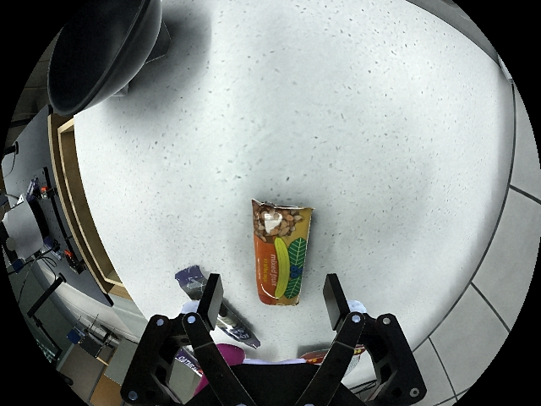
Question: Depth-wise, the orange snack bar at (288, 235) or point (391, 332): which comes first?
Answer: Point (391, 332) is nearer.

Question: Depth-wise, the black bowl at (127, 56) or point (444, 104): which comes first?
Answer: The black bowl at (127, 56) is nearer.

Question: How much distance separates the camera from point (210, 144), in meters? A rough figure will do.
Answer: It's about 0.13 meters away.

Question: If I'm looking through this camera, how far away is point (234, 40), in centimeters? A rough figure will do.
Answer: It's roughly 10 centimeters from the lens.

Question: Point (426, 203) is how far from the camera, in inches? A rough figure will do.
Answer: 6 inches.

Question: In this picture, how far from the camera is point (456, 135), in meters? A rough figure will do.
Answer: I'd say 0.12 meters.

